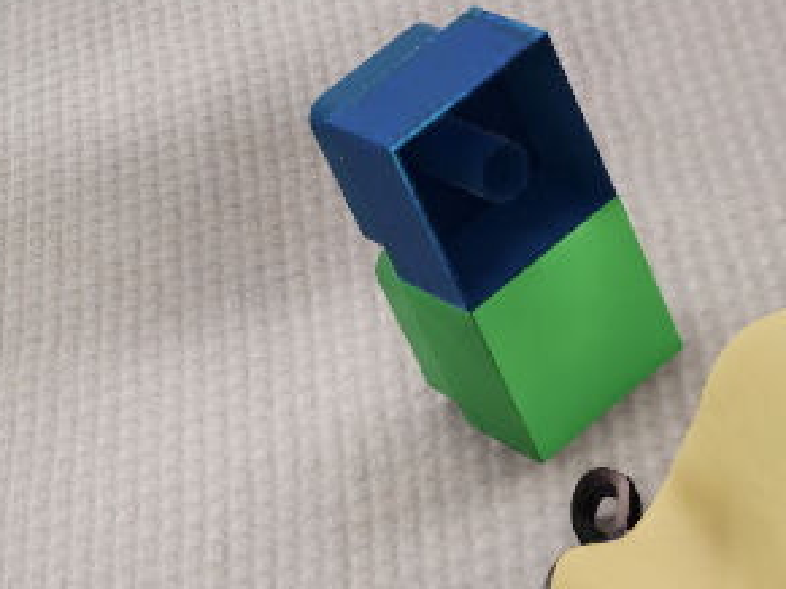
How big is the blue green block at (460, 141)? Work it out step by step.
True span ≈ 8.2 cm
Edges: (386, 44), (545, 252)
Apparent span = √((545 - 386)² + (252 - 44)²) = 262 px
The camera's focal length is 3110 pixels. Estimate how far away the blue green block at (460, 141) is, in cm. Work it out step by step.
Depth = focal length · true span / apparent span = 3110 · 8.2 / 262 = 97.3 cm
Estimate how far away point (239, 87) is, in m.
1.250
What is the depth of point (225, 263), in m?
1.150
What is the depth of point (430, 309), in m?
0.974
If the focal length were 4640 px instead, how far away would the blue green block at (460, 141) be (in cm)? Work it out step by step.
Depth = focal length · true span / apparent span = 4640 · 8.2 / 262 = 145.2 cm
